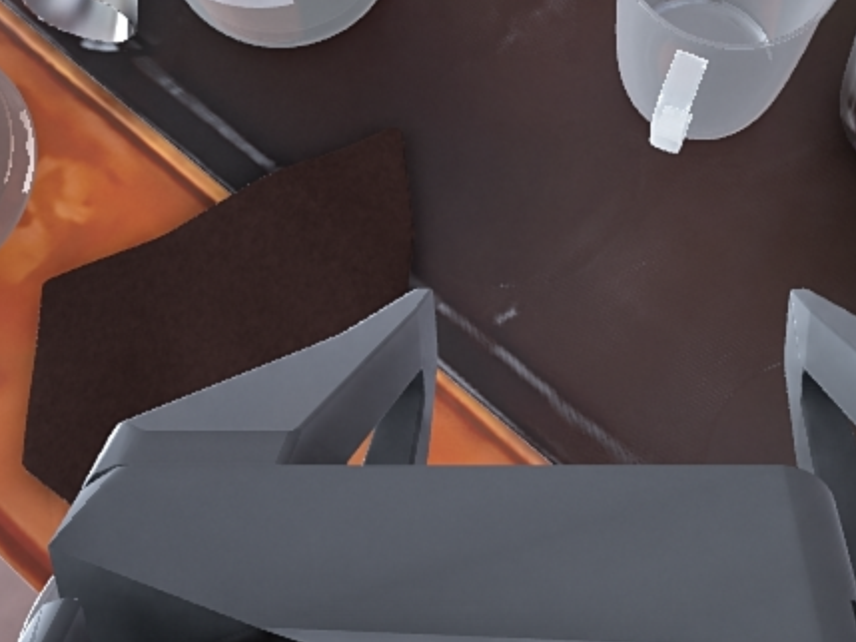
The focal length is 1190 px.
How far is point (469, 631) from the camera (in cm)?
9.7
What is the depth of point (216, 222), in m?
0.41
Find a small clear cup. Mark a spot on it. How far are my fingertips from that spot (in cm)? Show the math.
Where the fingertips would meet: at (611, 322), depth: about 19.3 cm
Small clear cup: at (707, 44), depth: about 35.2 cm
Forward = object depth - fingertip depth = 35.2 - 19.3 = 15.9 cm
Right of the fingertips: about 3.1 cm
Down from the fingertips: about -6.4 cm
Straight-line distance = sqrt(forward^2 + right^2 + down^2) = sqrt(15.9^2 + 3.1^2 + (-6.4)^2) = 17.4 cm
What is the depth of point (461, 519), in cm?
10.7
